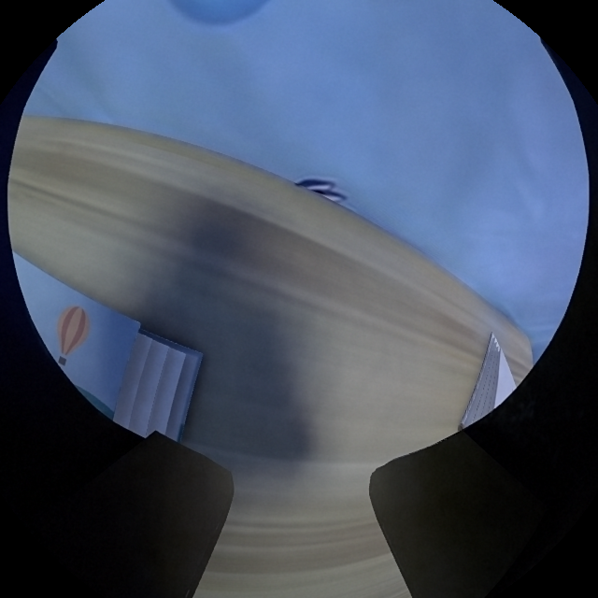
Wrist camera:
How far does the camera sit from the point at (476, 109)? I need it in cm. Round it. Use a full sentence.
The picture puts the point at (476, 109) at a depth of 7 centimetres.
How far does the camera sit from the point at (110, 373)? I need it in cm. Round it. Use a full sentence.
The picture puts the point at (110, 373) at a depth of 7 centimetres.
How far does the camera sit from the point at (371, 52)? I need it in cm. Round it. Use a full sentence.
The picture puts the point at (371, 52) at a depth of 7 centimetres.
How far does the camera sit from the point at (175, 65)? I need it in cm. Round it. Use a full sentence.
The picture puts the point at (175, 65) at a depth of 8 centimetres.
How far does the camera sit from the point at (455, 206)? I need it in cm. Round it. Use a full sentence.
The picture puts the point at (455, 206) at a depth of 14 centimetres.
How far does the camera sit from the point at (192, 360)? I need it in cm. Round it. Use a full sentence.
The picture puts the point at (192, 360) at a depth of 11 centimetres.
